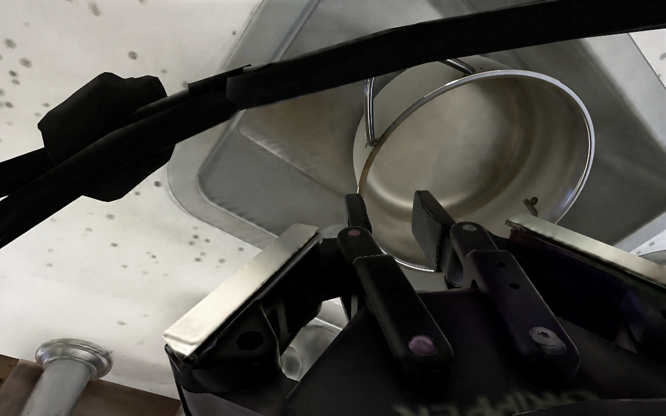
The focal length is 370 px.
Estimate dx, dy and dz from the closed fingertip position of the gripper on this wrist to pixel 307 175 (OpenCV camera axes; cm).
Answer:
(-4.3, -2.3, 8.1)

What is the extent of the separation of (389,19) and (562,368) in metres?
0.190

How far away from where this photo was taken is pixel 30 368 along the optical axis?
0.246 metres

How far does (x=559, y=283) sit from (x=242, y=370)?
0.099 meters

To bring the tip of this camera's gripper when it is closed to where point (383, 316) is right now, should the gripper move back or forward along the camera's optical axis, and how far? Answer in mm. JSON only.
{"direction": "back", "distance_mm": 91}

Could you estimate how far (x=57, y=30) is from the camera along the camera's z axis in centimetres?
13.5

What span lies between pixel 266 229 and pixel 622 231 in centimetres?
21.5

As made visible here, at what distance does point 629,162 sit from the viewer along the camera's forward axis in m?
0.233

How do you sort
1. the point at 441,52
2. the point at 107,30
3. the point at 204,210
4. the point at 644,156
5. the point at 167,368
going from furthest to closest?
the point at 167,368
the point at 644,156
the point at 204,210
the point at 107,30
the point at 441,52

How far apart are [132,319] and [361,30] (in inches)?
8.82

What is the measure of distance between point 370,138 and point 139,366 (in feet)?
0.757

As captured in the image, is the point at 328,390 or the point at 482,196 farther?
the point at 482,196

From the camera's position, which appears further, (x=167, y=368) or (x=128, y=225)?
(x=167, y=368)

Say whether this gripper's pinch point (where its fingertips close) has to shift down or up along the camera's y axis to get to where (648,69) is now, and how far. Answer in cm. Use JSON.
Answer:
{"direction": "up", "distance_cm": 6.1}

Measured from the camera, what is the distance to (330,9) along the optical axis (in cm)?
19.7

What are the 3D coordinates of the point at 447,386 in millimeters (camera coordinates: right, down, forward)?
(23, 35, 72)

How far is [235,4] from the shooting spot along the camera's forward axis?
0.444 ft

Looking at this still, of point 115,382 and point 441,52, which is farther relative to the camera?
point 115,382

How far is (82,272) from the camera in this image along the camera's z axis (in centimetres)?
20.6

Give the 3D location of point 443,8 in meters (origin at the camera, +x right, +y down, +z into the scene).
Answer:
(0.061, -0.110, 0.202)

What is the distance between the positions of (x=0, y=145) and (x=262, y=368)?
0.165 metres

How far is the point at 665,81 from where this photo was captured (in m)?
0.167

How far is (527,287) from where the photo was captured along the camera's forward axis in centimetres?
9.0

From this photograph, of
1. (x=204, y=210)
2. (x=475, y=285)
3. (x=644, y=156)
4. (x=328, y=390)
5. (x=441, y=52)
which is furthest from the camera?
(x=644, y=156)

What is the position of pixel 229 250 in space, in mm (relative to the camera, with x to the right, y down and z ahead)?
(-58, 24, 205)

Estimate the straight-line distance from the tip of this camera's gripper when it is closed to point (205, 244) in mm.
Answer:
101

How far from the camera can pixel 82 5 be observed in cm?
13.1
